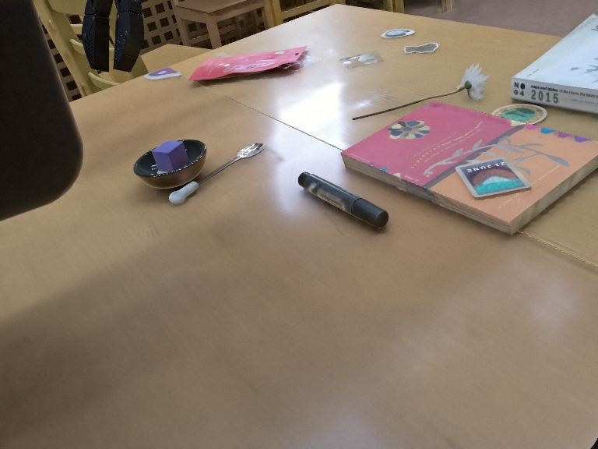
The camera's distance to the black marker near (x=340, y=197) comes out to 56.2 cm.
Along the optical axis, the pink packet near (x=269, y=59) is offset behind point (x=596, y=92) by 38.3 cm.
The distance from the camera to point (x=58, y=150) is 34.6 cm.
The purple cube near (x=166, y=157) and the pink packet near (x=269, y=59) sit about 40.8 cm from each other.
